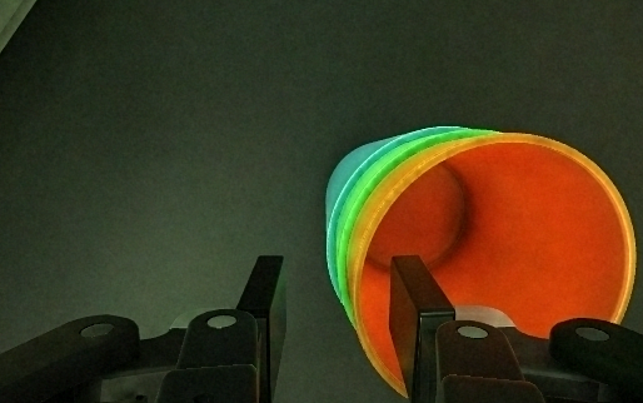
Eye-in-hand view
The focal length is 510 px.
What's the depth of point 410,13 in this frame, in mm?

approximately 238 mm

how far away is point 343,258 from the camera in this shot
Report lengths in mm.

approximately 147 mm

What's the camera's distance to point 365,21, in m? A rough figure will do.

approximately 0.24 m

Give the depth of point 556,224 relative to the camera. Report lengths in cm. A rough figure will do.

approximately 16 cm

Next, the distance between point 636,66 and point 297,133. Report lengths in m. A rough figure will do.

approximately 0.18 m

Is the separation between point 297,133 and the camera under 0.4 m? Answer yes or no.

yes

